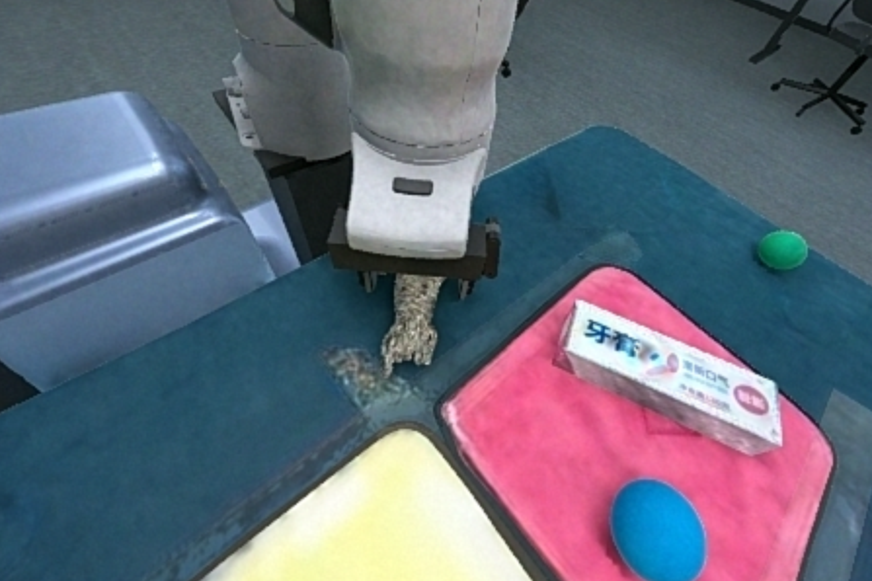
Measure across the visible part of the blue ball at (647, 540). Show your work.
Actual size: about 5.8 cm
Edge pixels: (622, 557), (694, 510)
Apparent size = sqrt((694 - 622)^2 + (557 - 510)^2) = 86 px
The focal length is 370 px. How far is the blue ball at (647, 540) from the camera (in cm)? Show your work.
Distance from the camera = focal length * actual size / apparent size = 370 * 5.8 / 86 = 25.0 cm
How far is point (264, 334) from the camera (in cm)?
34.7
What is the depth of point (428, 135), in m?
0.19
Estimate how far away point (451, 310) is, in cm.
39.1
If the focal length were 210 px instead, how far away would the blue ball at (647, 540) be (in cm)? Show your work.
Distance from the camera = focal length * actual size / apparent size = 210 * 5.8 / 86 = 14.2 cm
